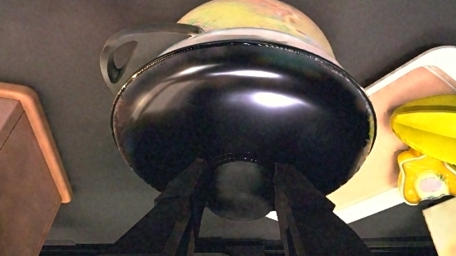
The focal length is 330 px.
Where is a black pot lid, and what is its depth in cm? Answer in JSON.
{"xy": [247, 119], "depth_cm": 12.1}
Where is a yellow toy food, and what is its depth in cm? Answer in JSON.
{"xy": [439, 120], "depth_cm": 20.7}
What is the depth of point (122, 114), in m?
0.130
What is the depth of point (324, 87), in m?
0.115
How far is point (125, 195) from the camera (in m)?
0.334
